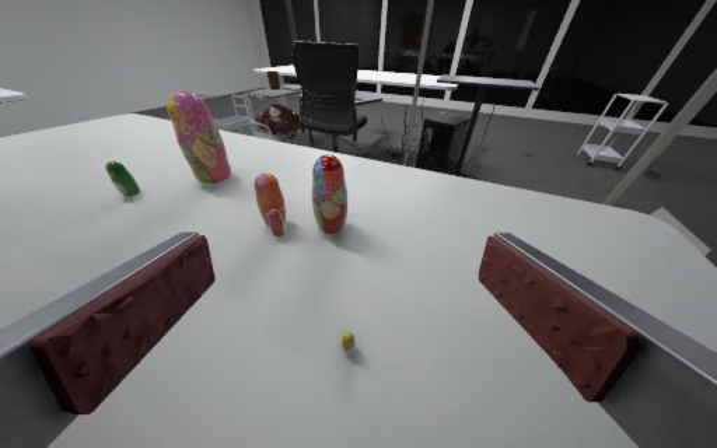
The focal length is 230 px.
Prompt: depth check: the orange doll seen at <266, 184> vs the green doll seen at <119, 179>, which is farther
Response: the green doll

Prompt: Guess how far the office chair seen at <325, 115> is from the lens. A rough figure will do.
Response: ~166 cm

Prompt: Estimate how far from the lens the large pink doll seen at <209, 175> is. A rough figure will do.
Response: ~48 cm

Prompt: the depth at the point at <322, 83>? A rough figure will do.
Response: ~149 cm

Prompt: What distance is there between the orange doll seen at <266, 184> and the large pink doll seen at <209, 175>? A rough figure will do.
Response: ~23 cm

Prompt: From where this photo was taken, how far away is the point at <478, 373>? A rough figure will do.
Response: ~23 cm

